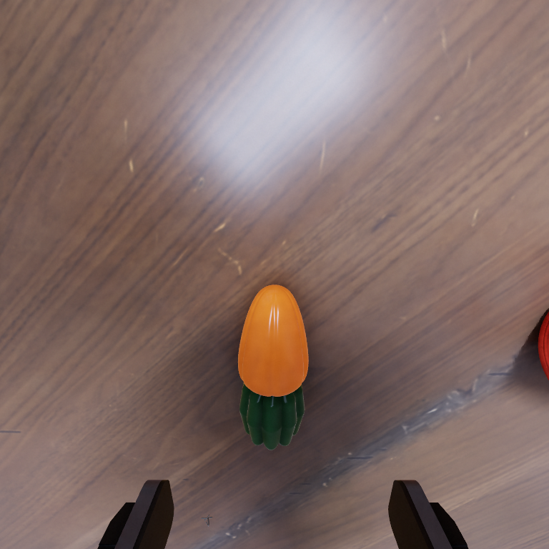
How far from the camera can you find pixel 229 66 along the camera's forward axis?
11.4 cm

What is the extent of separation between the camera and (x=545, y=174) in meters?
0.13

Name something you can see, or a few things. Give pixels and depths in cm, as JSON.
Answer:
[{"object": "toy carrot", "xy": [271, 348], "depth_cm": 11.8}]

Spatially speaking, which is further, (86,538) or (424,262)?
(86,538)

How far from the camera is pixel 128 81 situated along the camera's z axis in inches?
4.56

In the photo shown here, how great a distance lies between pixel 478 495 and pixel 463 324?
0.16 meters

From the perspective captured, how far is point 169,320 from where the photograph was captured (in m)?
0.15

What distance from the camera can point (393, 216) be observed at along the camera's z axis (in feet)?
0.44

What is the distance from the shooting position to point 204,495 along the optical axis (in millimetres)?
204

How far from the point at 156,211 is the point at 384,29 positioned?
13.6cm

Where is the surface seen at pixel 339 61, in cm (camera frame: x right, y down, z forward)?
(2.9, -9.6, 11.3)

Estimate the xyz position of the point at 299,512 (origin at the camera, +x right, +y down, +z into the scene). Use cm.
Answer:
(2.1, 20.1, 21.0)

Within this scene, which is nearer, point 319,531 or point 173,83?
point 173,83

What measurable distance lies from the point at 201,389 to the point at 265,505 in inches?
5.01

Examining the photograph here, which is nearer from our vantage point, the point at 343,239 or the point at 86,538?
the point at 343,239

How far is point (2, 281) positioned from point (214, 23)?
0.18 m

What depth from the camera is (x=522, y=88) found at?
11.5 cm

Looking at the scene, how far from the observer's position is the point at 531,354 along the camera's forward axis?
0.16m
